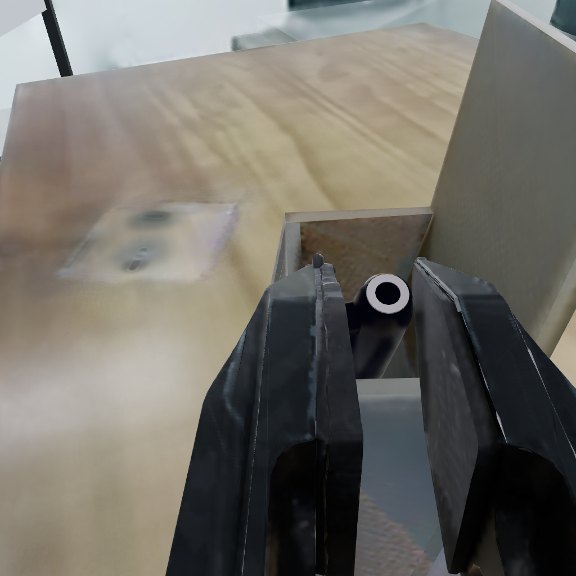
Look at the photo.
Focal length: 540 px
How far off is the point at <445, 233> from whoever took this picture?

~6.2 in

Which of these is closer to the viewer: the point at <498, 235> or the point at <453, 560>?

The point at <453, 560>

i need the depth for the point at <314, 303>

~2.9 in

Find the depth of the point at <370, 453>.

~4.9 in

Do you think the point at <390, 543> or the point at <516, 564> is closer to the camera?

The point at <516, 564>

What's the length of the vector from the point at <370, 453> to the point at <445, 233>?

~2.7 in

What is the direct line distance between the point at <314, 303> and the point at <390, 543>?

~3.9 in

